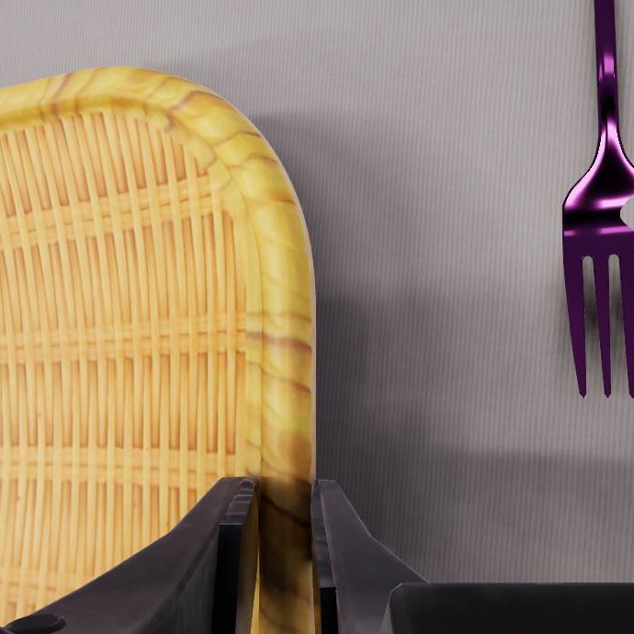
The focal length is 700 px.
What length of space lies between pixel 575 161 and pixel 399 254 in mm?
52

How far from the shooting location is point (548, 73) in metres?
0.184

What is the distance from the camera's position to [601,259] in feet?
0.571

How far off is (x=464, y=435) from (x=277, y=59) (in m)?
0.126

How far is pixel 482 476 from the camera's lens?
0.185 m

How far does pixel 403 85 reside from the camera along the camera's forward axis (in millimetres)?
199

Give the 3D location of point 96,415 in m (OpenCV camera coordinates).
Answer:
(-0.058, 0.026, 0.185)

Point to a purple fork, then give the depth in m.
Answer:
(591, 234), 0.177 m

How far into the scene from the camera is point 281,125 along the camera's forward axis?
21.4cm

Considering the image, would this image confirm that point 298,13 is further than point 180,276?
Yes

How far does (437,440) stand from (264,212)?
0.083 metres

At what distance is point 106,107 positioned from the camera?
0.174 metres

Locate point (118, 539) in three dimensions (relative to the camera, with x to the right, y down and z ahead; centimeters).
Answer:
(-5.0, 5.6, 17.7)

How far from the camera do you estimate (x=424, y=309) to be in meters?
0.194

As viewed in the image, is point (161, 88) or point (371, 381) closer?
point (161, 88)

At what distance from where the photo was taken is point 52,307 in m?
0.193

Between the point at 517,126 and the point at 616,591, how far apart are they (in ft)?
0.562

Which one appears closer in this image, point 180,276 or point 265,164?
point 265,164
